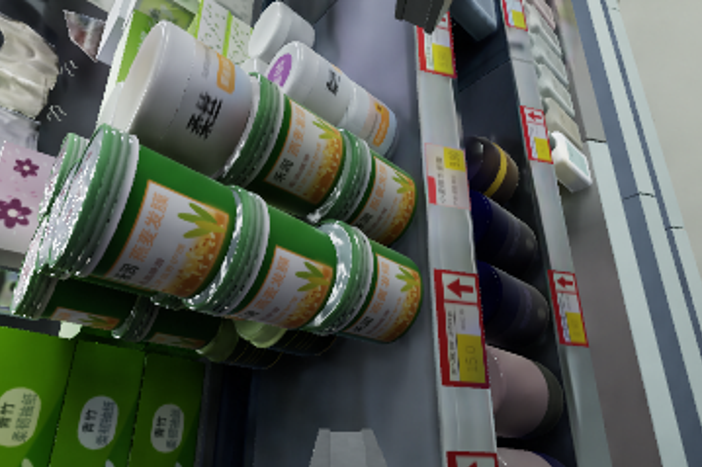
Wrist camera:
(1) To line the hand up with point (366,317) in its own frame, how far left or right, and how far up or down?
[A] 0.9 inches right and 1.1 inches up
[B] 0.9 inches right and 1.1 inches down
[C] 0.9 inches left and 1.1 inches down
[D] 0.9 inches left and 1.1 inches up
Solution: [A]
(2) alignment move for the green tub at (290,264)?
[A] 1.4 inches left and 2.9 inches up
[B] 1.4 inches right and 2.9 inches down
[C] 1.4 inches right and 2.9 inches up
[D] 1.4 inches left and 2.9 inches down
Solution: [A]
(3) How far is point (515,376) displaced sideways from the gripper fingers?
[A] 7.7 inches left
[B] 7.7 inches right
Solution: [B]
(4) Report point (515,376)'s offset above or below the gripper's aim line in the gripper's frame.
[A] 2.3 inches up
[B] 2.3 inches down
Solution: [B]
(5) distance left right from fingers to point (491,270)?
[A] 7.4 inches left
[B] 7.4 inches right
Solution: [B]
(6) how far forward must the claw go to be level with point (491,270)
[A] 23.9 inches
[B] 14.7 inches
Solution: [B]
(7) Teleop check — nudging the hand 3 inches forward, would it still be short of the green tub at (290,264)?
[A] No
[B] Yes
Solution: [B]
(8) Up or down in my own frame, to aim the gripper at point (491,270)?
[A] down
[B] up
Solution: [B]
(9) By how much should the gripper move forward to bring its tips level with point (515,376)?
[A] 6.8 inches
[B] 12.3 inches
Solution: [B]
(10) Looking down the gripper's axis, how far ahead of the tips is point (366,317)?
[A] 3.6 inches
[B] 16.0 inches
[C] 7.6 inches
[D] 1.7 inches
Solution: [C]
